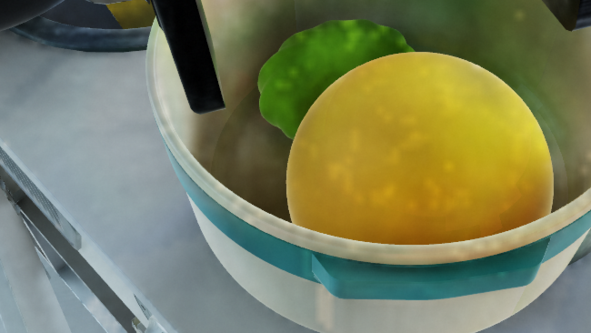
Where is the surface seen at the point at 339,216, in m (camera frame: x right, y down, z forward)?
(0.010, 0.011, 0.165)

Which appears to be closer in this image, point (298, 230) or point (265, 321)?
point (298, 230)

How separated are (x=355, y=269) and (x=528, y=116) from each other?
56 mm

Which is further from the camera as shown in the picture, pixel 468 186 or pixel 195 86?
pixel 468 186

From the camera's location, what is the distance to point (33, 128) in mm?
287

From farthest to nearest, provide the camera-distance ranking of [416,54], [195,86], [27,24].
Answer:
[27,24] > [416,54] > [195,86]

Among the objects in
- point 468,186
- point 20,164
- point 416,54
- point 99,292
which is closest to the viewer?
point 468,186

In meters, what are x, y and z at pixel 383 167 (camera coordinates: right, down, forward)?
(0.018, 0.000, 0.159)

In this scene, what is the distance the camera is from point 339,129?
6.57 inches

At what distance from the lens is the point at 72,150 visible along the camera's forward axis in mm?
279

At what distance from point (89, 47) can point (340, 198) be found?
18.2 cm

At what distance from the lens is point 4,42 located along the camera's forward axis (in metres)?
0.316

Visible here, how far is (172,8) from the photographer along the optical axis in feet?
0.401

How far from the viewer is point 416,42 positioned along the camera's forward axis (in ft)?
0.849

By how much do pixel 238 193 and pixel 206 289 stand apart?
3.6 centimetres

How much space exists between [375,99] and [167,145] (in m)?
0.048

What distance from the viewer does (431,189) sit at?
0.513 ft

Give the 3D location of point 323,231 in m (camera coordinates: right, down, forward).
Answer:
(0.006, 0.015, 0.170)

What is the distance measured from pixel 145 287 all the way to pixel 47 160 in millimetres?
67

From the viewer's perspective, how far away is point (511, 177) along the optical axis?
16.0 centimetres

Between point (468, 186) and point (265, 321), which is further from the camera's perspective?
point (265, 321)

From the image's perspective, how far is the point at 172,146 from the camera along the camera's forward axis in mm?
168

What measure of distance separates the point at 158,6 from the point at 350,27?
0.108m
